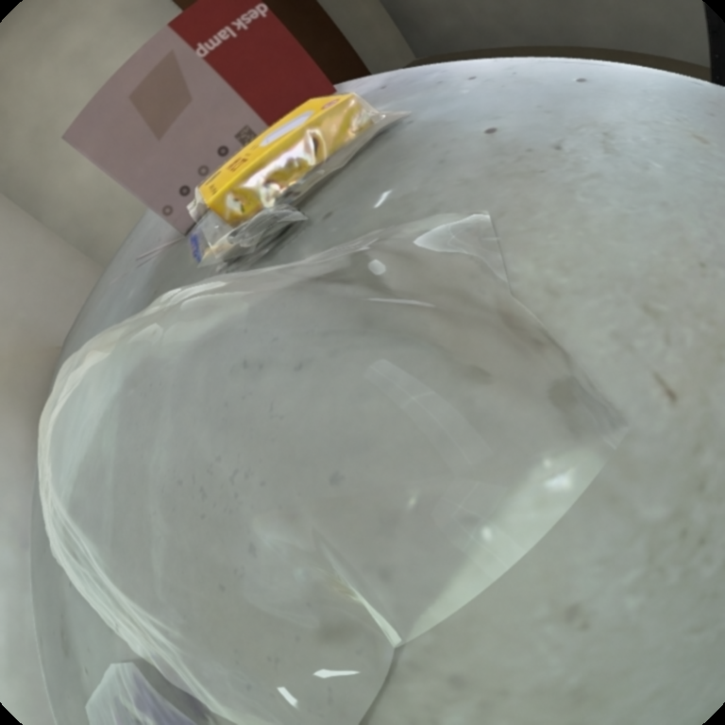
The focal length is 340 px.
Operator: Determine whether the yellow box at (221, 208) or the large clear plastic bag at (385, 390) is closer to the camera. Reply in plain English.
Robot: The large clear plastic bag is the nearer one.
Operator: How far is the small clear plastic bag at (250, 231) from where the picture was taken, in centimeters? Reply in plain English.
Robot: 18.5cm, roughly.
Operator: What is the direct line distance between the yellow box at (221, 208) and the point at (144, 54), in centimeters? Reply in plain English.
Robot: My estimate is 25.1cm.
